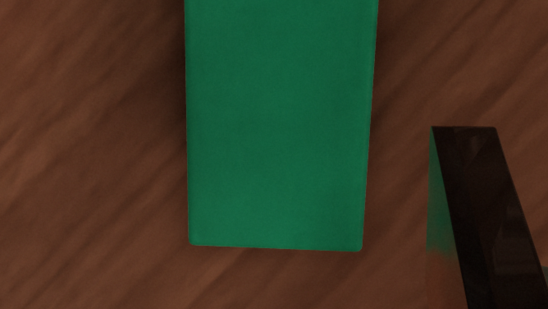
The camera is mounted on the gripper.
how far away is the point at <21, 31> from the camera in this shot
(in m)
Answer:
I'd say 0.200 m.
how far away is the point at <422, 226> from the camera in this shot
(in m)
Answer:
I'd say 0.215 m.
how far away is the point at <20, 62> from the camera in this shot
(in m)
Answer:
I'd say 0.203 m.
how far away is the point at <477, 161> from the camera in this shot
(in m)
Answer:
I'd say 0.113 m.
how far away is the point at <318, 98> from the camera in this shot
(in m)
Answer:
I'd say 0.170 m.
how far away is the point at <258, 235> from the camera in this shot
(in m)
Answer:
I'd say 0.182 m.
